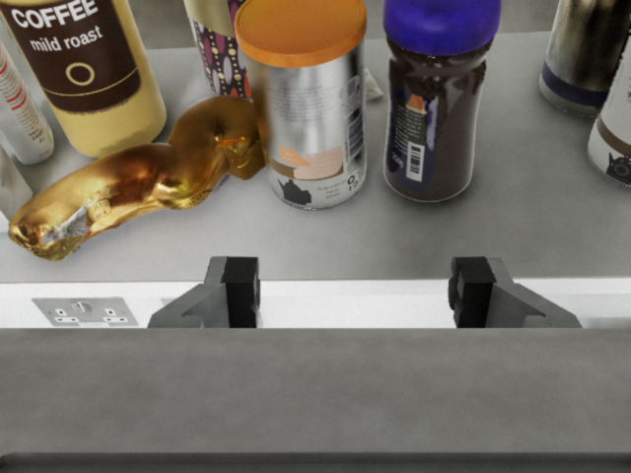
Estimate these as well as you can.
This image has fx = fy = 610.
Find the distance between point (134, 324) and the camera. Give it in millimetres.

982 mm

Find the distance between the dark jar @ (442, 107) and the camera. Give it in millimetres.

356 mm

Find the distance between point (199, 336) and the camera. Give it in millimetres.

140 mm

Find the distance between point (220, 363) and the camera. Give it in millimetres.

132 mm

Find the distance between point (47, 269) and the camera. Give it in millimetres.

415 mm

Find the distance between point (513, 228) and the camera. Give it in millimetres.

404 mm

